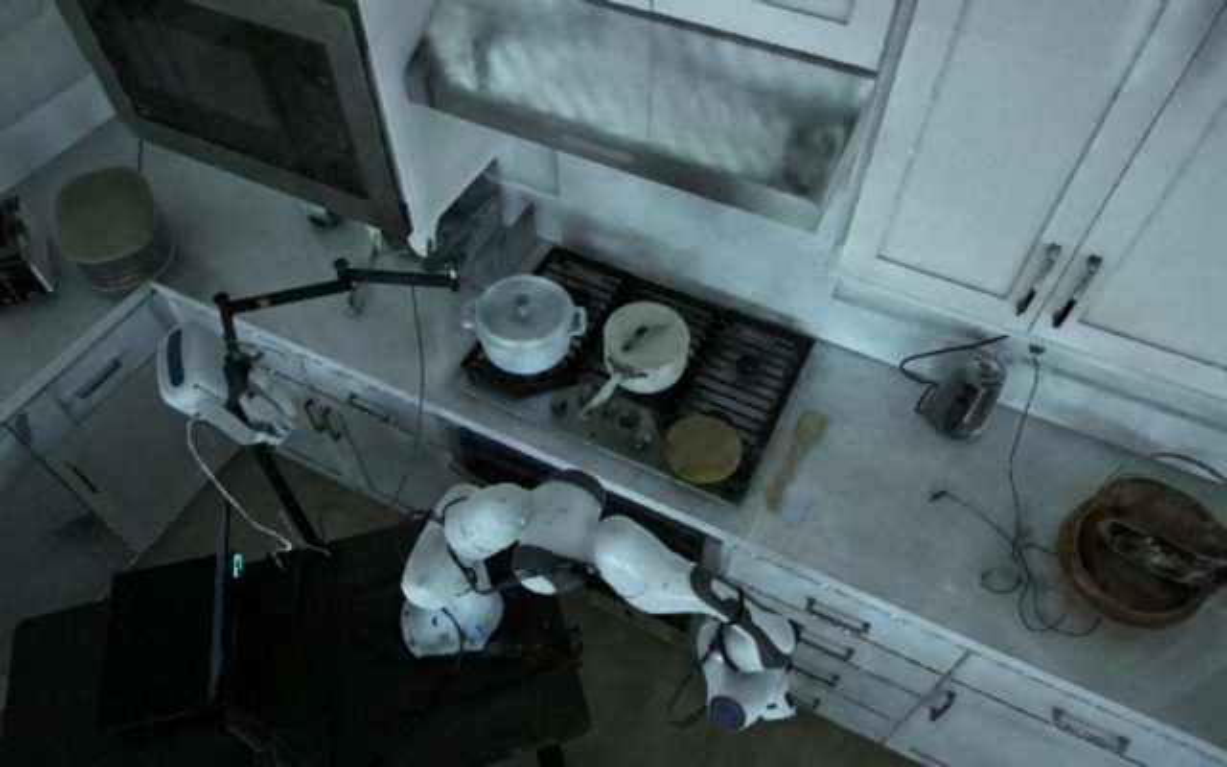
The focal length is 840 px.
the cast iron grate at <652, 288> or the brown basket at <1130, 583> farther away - The cast iron grate
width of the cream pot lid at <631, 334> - 0.20 meters
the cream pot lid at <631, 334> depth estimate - 1.97 meters
